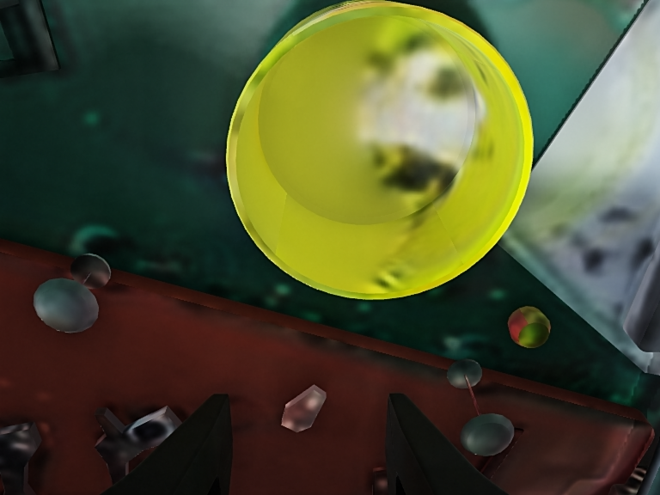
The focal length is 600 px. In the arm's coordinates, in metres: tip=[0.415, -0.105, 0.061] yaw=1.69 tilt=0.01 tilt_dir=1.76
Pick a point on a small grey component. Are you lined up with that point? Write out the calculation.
Small grey component: at (121, 443)
Going straight down, the gripper lands at: (309, 398)
Offset right in the image ≈ -0.039 m
Offset up in the image ≈ -0.010 m
Image right, in the arm's axes = (cos(yaw), sin(yaw)) = (cos(1.69), sin(1.69)) = (-0.119, 0.993)
Image up, in the arm's axes = (-sin(yaw), cos(yaw)) = (-0.993, -0.119)
Move = offset right · image right + offset up · image up = -0.039 · (-0.119, 0.993) + (-0.010) · (-0.993, -0.119) = (0.015, -0.038) m
New position = tip + move = (0.415, -0.105) + (0.015, -0.038) = (0.430, -0.143) m
Distance to move = √(0.015² + (-0.038)²) = 0.041 m
Lined up (within 0.02 m)? 0.041 ≥ 0.02, so no
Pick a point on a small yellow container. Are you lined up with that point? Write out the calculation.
Small yellow container: at (395, 135)
Going straight down, the gripper lands at: (309, 398)
Offset right in the image ≈ 0.015 m
Offset up in the image ≈ 0.052 m
Image right, in the arm's axes = (cos(yaw), sin(yaw)) = (cos(1.69), sin(1.69)) = (-0.119, 0.993)
Image up, in the arm's axes = (-sin(yaw), cos(yaw)) = (-0.993, -0.119)
Move = offset right · image right + offset up · image up = 0.015 · (-0.119, 0.993) + 0.052 · (-0.993, -0.119) = (-0.053, 0.009) m
New position = tip + move = (0.415, -0.105) + (-0.053, 0.009) = (0.362, -0.096) m
Distance to move = √((-0.053)² + 0.009²) = 0.054 m
Lined up (within 0.02 m)? 0.054 ≥ 0.02, so no
